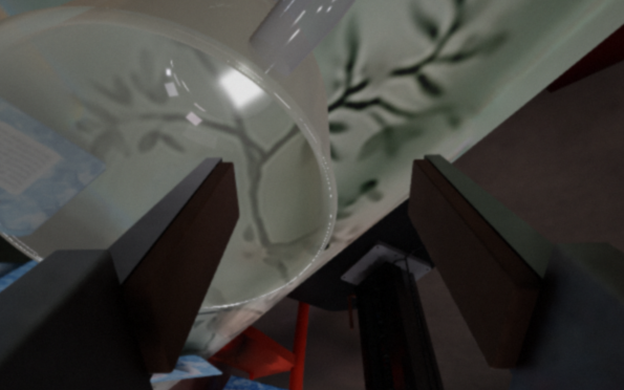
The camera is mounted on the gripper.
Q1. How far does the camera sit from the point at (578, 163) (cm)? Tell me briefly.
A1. From the viewpoint of this photo, the point at (578, 163) is 108.4 centimeters away.

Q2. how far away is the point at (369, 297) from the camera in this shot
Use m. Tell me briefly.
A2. The camera sees the point at (369, 297) at a depth of 0.909 meters.

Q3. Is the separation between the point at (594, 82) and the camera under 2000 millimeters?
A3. yes

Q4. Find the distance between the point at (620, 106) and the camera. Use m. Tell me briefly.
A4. Measured from the camera, the point at (620, 106) is 0.957 meters away.

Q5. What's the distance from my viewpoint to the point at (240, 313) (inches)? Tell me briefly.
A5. In this image, the depth of the point at (240, 313) is roughly 11.4 inches.

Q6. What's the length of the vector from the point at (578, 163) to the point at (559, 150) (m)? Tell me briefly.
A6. The point at (578, 163) and the point at (559, 150) are 0.096 meters apart.

